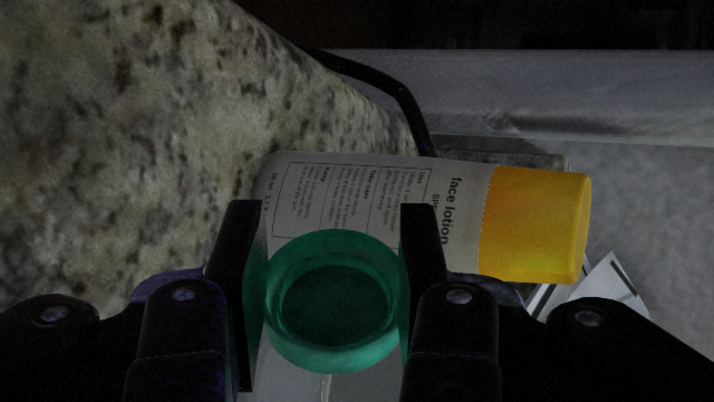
1. Compared with the point at <316, 210>, is the green round cap located at <304, 310> farther from the camera?
No.
2. Compared with the point at <452, 146>, is the point at <711, 226> farther from the camera?
No.
3. Compared with the point at <2, 287>, is the point at <546, 82> farther from the camera?
Yes.
